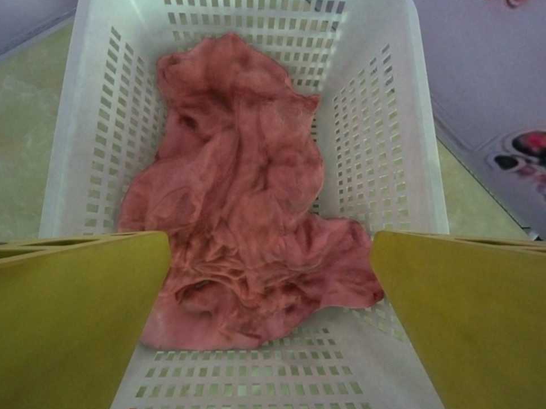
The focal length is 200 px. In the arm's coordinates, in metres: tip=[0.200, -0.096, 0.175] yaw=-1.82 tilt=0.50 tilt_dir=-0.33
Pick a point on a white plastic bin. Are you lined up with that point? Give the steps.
White plastic bin: pixel (138, 25)
Spot straight below the gripper: (257, 238)
Error right in the picture ≈ -0.112 m
Error up in the picture ≈ 0.195 m
Picture right, in the arm's axes = (cos(yaw), sin(yaw)) = (cos(-1.82), sin(-1.82)) = (-0.247, -0.969)
Picture up, in the arm's axes = (-sin(yaw), cos(yaw)) = (0.969, -0.247)
Move = error right * picture right + error up * picture up = -0.112 * (-0.247, -0.969) + 0.195 * (0.969, -0.247) = (0.217, 0.060) m
Target = tip + move = (0.200, -0.096) + (0.217, 0.060) = (0.417, -0.036) m
Length of the move = sqrt(0.217^2 + 0.060^2) = 0.225 m
Lined up (within 0.02 m)? 0.225 >= 0.02, so no
